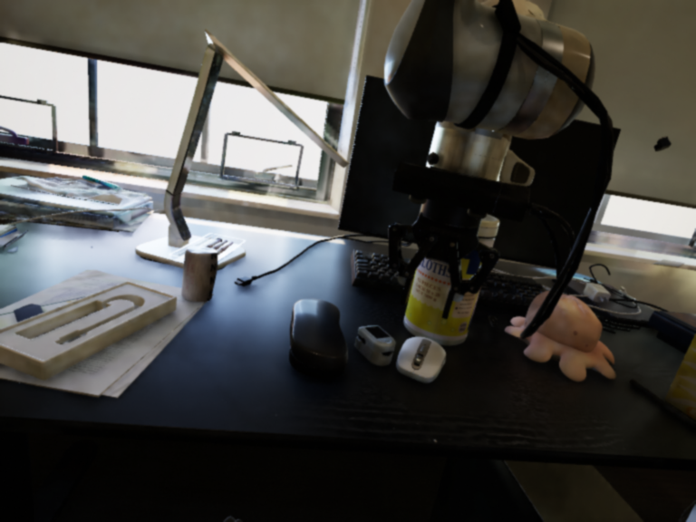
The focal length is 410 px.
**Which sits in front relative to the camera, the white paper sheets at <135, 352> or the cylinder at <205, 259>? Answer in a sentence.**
Looking at the white paper sheets at <135, 352> and the cylinder at <205, 259>, what sits nearer the lens is the white paper sheets.

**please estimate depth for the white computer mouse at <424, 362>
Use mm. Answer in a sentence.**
Relative to the camera, the white computer mouse at <424, 362> sits at a depth of 546 mm.

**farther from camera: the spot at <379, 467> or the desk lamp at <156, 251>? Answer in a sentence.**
For the spot at <379, 467> versus the desk lamp at <156, 251>, the deeper object is the spot at <379, 467>.

